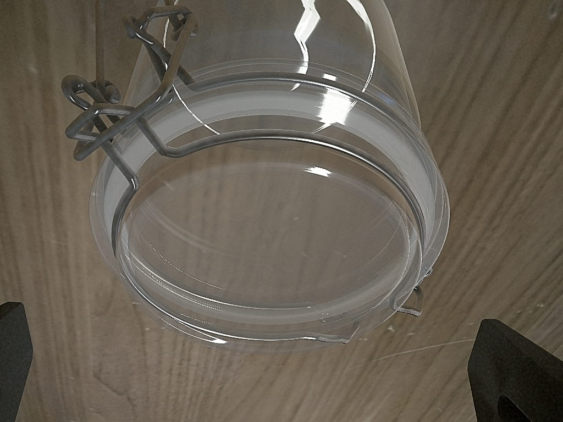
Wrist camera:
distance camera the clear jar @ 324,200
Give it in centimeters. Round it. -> 11 centimetres
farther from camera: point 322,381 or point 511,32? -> point 322,381
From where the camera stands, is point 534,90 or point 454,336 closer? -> point 534,90
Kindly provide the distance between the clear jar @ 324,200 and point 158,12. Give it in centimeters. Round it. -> 5 centimetres
